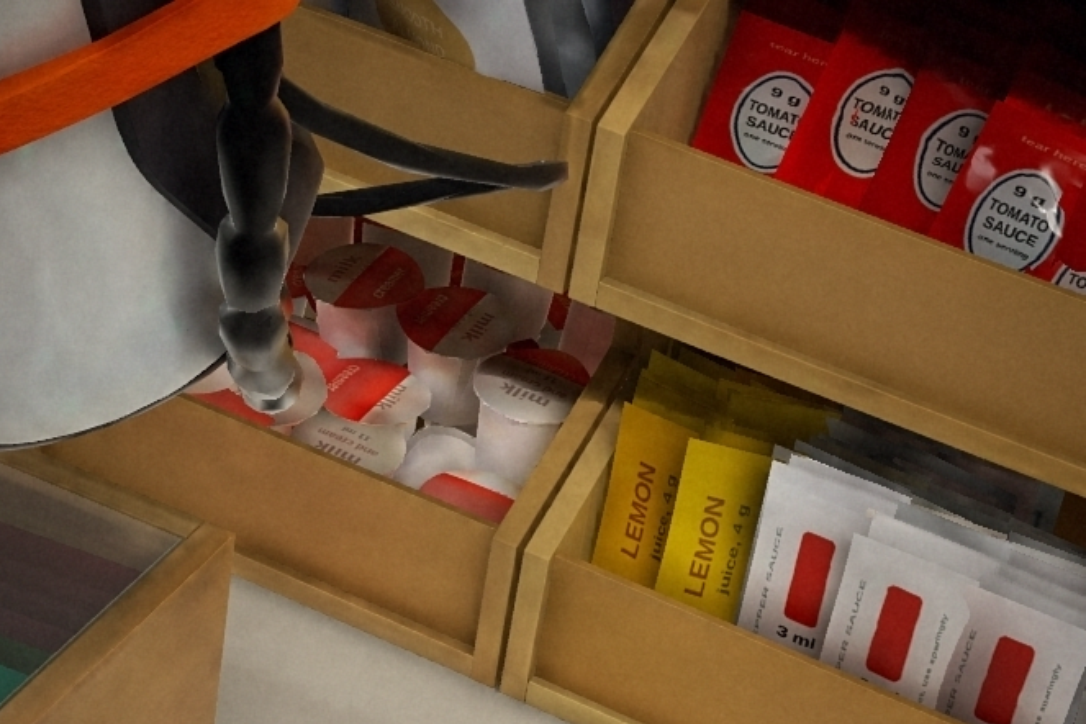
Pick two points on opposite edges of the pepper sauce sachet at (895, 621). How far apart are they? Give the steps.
True span ≈ 3.3 cm
Opposite edges: (837, 599), (956, 644)
Span in the image = √((956 − 837)² + (644 − 599)²) = 127 px
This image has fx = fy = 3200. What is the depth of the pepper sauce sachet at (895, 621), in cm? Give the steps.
Depth = focal length × true span / span in the image = 3200 × 3.3 / 127 = 83.1 cm
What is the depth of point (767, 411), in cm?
85.7
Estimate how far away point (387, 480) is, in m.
0.88
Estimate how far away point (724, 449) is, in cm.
84.6
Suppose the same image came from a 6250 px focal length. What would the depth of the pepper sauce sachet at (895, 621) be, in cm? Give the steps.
Depth = focal length × true span / span in the image = 6250 × 3.3 / 127 = 162.4 cm
